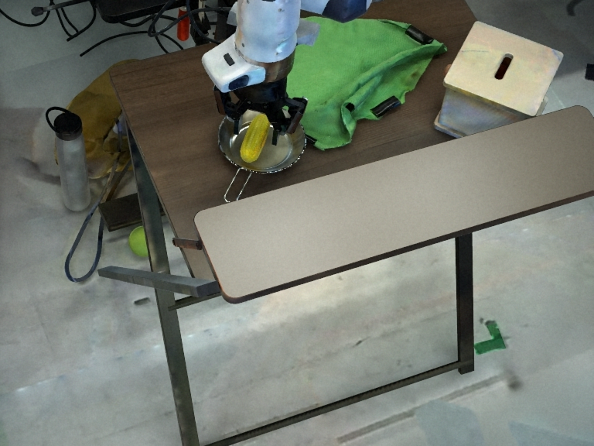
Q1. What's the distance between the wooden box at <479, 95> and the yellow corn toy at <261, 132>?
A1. Around 34 centimetres

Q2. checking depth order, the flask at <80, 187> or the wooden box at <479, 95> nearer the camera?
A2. The wooden box

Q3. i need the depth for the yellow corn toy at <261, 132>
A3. Around 200 centimetres

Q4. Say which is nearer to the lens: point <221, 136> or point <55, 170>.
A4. Point <221, 136>

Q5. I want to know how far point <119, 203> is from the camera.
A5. Around 273 centimetres

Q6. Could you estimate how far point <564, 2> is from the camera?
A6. Around 323 centimetres

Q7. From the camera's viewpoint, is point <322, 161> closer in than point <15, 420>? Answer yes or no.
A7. Yes

